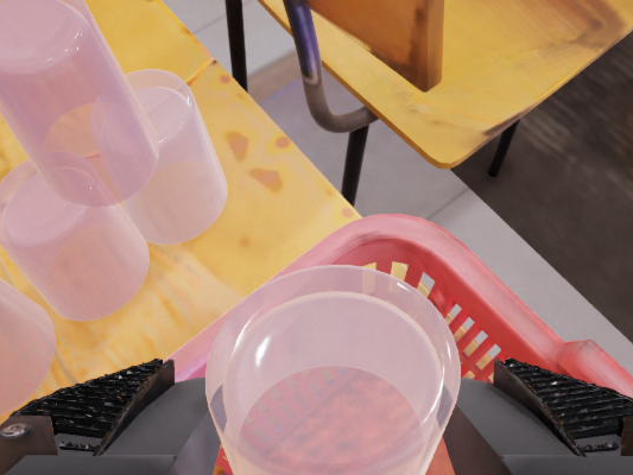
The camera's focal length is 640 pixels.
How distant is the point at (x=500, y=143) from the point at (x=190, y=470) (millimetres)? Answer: 971 millimetres
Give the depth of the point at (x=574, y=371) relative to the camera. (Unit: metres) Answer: 0.237 metres
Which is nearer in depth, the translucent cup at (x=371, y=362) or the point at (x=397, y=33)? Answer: the translucent cup at (x=371, y=362)
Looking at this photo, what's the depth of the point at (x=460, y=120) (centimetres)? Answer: 61.0 centimetres
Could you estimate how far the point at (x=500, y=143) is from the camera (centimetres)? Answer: 101.9 centimetres
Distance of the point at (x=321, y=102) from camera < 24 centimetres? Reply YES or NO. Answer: NO
